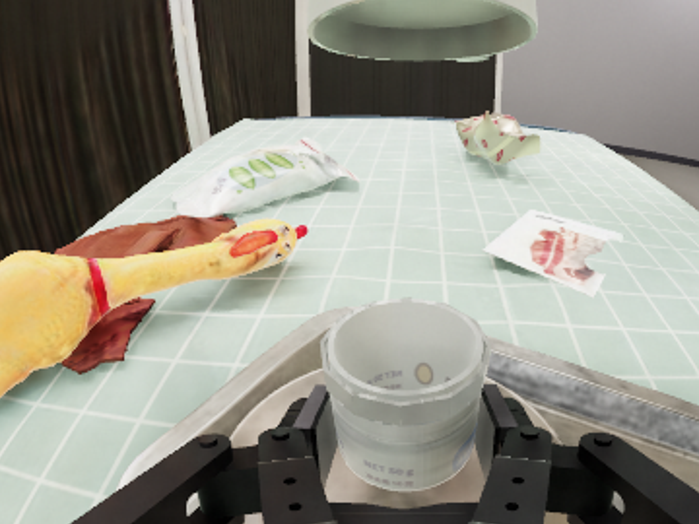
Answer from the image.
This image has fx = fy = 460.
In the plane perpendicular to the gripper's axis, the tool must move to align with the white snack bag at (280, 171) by 125 millimetres to the left and 113 millimetres up.
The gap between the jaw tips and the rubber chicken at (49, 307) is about 201 millimetres.
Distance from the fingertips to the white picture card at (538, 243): 254 millimetres.
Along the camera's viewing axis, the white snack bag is 427 millimetres out.
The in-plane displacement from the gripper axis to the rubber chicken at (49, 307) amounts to 192 millimetres to the left and 29 millimetres up.
